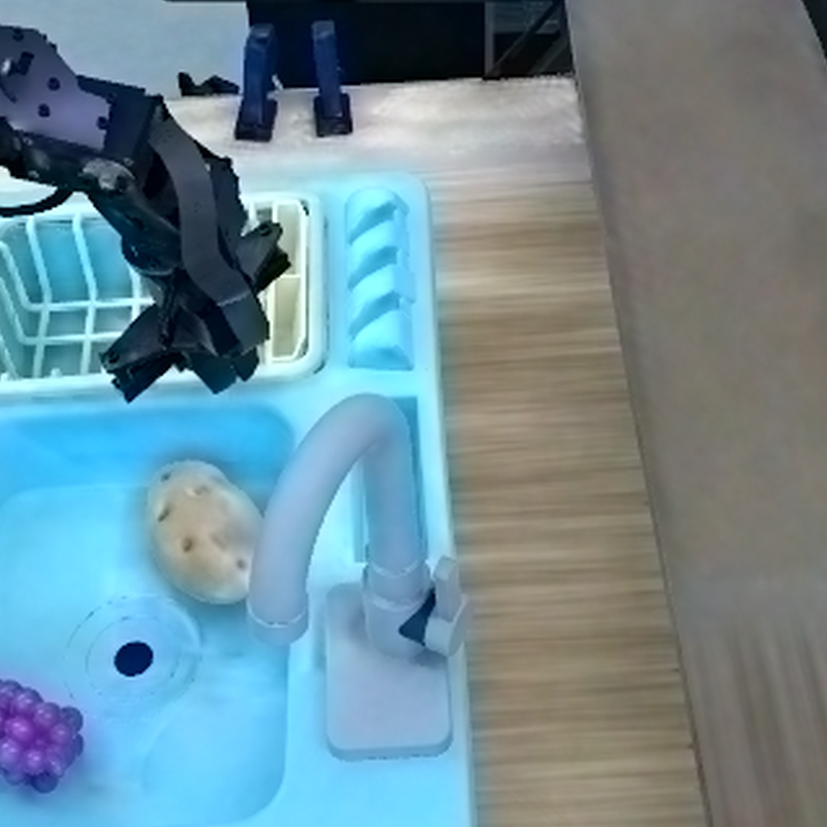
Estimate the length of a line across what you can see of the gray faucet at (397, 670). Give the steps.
Real span ≈ 5.0 cm
Edges: (327, 672), (448, 669)
Span in pixels = sqrt((448 - 327)^2 + (672 - 669)^2) = 121 px
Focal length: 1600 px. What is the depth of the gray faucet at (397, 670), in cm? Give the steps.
Depth = focal length * real span / span in pixels = 1600 * 5.0 / 121 = 66.1 cm
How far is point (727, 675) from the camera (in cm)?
64.9
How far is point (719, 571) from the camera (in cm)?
68.3
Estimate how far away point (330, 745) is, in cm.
64.2
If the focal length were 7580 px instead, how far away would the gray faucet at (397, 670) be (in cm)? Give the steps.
Depth = focal length * real span / span in pixels = 7580 * 5.0 / 121 = 313.2 cm
